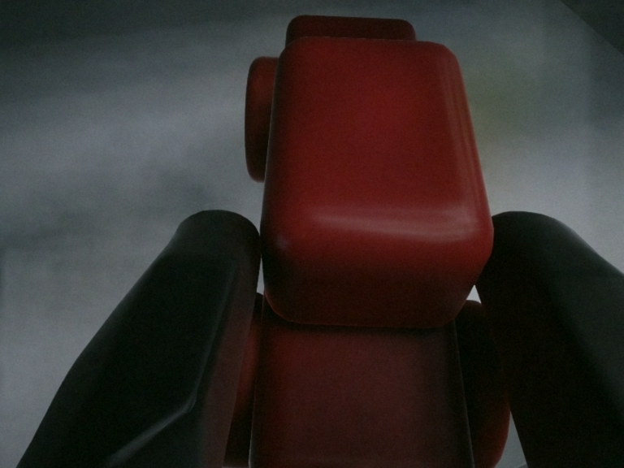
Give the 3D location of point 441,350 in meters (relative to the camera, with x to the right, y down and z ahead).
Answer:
(0.023, 0.021, 0.099)

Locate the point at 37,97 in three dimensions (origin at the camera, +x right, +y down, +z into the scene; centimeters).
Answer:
(-15.0, -7.4, 30.5)

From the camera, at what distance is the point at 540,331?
73 mm

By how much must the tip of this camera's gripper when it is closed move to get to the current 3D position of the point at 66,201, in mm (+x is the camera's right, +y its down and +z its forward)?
(-125, -15, 158)

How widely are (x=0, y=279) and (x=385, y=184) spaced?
0.683 feet

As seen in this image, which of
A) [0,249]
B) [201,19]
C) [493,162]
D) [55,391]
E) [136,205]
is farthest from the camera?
[201,19]

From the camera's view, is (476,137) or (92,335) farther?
(476,137)

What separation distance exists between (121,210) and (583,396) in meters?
0.237

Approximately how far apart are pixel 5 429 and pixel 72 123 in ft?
0.535

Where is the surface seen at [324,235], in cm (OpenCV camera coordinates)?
(0.2, 0.0, 7.9)

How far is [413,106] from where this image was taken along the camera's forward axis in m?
0.092

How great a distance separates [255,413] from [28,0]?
367mm

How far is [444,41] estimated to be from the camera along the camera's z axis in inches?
15.32

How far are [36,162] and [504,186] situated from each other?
0.243 m

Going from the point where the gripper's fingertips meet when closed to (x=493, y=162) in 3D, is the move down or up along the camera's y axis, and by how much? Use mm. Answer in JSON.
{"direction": "up", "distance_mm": 40}

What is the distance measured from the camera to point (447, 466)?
0.088 meters

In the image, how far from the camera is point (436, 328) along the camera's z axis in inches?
4.01

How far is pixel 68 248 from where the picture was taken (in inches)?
9.72

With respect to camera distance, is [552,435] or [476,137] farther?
[476,137]

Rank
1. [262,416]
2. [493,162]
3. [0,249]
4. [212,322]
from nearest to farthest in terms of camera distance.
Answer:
1. [212,322]
2. [262,416]
3. [0,249]
4. [493,162]

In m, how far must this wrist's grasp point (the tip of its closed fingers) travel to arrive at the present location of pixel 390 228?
0.026

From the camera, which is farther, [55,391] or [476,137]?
[476,137]

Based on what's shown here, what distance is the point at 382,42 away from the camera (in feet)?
0.336

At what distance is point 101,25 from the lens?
1.160 feet

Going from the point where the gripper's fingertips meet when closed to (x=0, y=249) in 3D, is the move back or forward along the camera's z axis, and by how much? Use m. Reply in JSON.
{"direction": "forward", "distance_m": 0.138}

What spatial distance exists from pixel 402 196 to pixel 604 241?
0.248 m

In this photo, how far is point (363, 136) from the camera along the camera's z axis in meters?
0.088
